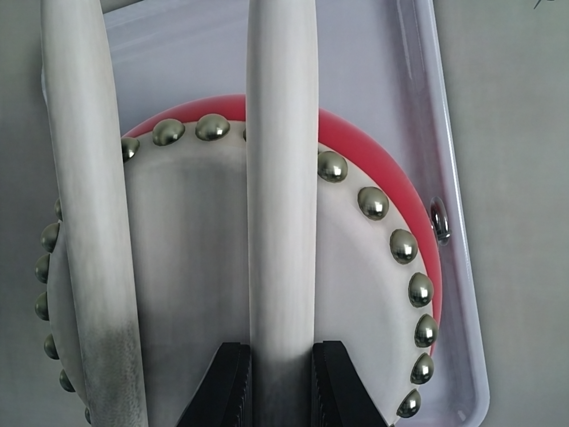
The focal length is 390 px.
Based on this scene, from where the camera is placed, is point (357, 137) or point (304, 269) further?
point (357, 137)

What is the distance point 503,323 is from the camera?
20.6 cm

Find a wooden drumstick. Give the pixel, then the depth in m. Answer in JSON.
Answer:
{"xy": [274, 270], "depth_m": 0.076}

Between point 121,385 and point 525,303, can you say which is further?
point 525,303

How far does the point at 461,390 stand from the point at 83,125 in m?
0.22

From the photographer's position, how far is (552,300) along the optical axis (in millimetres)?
199

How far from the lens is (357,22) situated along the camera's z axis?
180mm

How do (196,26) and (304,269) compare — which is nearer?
(304,269)

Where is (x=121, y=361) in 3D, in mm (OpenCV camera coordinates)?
(-42, 38, 100)

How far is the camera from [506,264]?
7.82 inches

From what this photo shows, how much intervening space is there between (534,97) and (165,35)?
18.0cm

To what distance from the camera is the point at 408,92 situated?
18.2cm

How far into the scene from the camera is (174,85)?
0.660ft

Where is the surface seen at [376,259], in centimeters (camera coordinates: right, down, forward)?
(2.3, 1.1, 9.6)

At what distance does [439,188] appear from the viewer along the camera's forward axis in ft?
0.60

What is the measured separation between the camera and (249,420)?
82 mm

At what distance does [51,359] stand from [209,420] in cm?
25.5

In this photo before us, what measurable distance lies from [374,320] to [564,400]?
0.613 ft
